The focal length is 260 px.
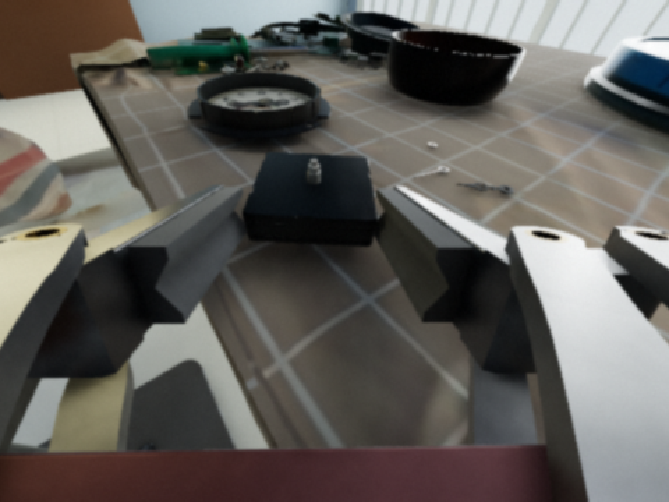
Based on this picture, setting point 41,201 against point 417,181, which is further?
point 41,201

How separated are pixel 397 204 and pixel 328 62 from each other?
15.69 inches

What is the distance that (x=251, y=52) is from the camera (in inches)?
13.81

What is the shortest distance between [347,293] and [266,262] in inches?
1.60

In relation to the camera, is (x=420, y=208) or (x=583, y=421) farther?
(x=420, y=208)

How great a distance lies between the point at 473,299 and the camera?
0.06 metres

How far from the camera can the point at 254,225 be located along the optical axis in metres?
0.11

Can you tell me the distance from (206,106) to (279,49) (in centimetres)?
24.4

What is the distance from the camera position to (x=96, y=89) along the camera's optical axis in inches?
10.17

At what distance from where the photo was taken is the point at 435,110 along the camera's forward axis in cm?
27.5

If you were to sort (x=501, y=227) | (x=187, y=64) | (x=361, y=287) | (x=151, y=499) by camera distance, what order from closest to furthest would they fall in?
(x=151, y=499), (x=361, y=287), (x=501, y=227), (x=187, y=64)

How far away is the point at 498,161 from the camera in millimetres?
209

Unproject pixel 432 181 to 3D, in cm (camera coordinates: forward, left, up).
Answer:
(18.2, -6.5, 4.7)

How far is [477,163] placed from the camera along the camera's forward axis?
20.4 centimetres

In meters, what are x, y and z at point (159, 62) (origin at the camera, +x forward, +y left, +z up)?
(0.303, 0.209, 0.224)

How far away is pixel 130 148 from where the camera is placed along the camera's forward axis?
0.607 feet

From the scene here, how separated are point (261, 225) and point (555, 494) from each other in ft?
0.34

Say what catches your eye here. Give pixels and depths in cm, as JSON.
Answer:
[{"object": "round black casing", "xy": [448, 81], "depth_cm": 25.5}, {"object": "black square clock movement", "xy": [276, 208], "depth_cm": 10.9}, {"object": "green soldering iron", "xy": [208, 52], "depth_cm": 32.3}]
